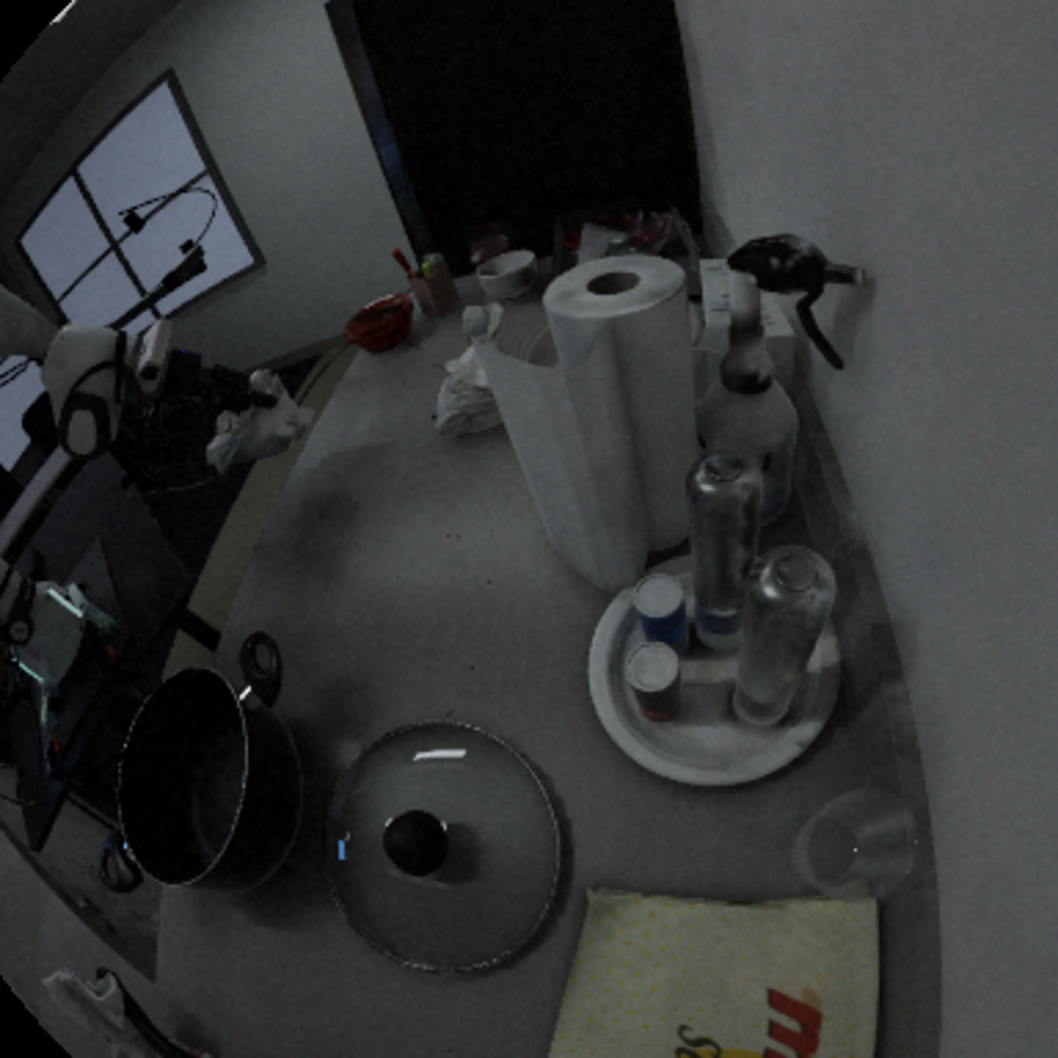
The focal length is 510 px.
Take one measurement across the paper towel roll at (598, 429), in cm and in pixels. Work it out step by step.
True size ≈ 15.7 cm
Edge pixels: (521, 460), (694, 392)
Apparent size = √((694 - 521)² + (460 - 392)²) = 186 px
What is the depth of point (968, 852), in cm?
19.6
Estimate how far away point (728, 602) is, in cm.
38.7
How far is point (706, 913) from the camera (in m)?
0.314
